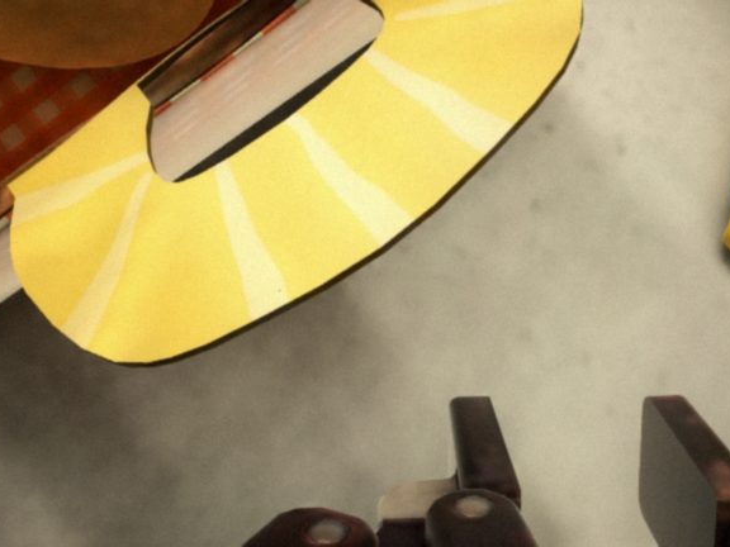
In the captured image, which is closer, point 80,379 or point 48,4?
point 48,4

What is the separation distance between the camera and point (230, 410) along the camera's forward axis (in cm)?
22.1

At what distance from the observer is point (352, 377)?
22.2cm

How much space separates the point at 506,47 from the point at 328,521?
61mm

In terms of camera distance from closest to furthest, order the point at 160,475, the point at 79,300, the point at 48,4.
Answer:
the point at 79,300, the point at 48,4, the point at 160,475

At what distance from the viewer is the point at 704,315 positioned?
0.223 metres

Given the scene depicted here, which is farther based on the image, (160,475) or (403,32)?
(160,475)

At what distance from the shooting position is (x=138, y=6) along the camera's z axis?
0.582 ft

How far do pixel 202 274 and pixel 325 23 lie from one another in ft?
0.218

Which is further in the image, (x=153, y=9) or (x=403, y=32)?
(x=153, y=9)

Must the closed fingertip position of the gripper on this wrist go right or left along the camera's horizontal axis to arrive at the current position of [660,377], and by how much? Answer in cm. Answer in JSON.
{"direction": "right", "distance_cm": 3.3}

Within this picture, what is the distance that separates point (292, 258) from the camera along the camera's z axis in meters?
0.110

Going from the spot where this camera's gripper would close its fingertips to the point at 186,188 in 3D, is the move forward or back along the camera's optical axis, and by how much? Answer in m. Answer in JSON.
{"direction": "back", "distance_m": 0.048}

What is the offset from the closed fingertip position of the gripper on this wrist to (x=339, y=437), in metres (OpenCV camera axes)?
(-0.040, 0.007, 0.053)

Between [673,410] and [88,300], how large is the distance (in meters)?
0.093

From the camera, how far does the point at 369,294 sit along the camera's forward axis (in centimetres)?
22.5

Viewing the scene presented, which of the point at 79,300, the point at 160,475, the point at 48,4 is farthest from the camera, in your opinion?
the point at 160,475

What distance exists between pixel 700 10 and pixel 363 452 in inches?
5.23

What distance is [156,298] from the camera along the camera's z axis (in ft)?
0.372

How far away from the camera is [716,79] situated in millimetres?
232

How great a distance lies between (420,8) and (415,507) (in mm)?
66

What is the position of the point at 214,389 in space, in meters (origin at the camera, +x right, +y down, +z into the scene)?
(-0.035, 0.027, 0.222)

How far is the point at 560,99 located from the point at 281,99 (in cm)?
6.7

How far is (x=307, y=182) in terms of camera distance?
11.5 cm

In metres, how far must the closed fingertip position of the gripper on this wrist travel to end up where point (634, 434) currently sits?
0.058

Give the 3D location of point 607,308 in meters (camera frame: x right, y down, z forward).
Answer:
(0.056, 0.008, 0.223)

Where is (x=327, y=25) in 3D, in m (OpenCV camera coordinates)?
(-0.006, -0.043, 0.167)
